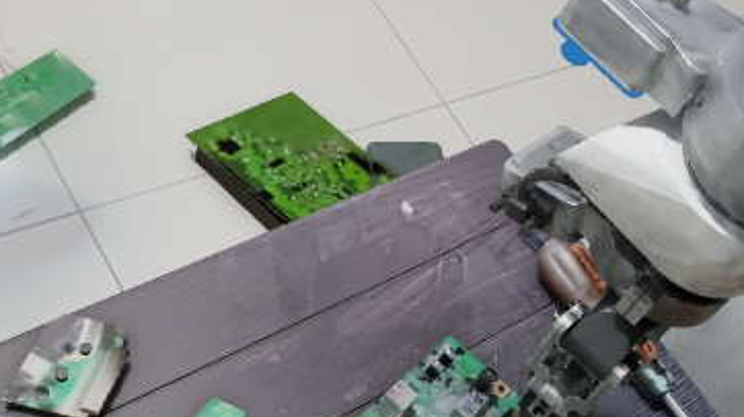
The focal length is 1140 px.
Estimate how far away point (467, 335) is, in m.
0.67
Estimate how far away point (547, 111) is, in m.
1.32
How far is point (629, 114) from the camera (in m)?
1.37
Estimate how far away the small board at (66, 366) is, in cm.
58.3
